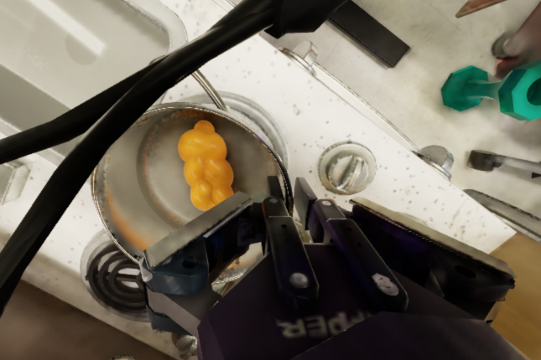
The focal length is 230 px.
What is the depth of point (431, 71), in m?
0.701
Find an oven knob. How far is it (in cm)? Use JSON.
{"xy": [439, 151], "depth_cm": 25.4}
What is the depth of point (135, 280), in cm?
25.4
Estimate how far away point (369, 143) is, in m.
0.207
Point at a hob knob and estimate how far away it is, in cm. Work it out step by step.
Pixel: (349, 172)
Edge pixels: (334, 186), (363, 157)
Apparent size = √((363 - 334)² + (186 - 157)²) = 41 px
Physical size ≈ 3.5 cm
Depth = focal length × physical size / apparent size = 230 × 3.5 / 41 = 19.6 cm
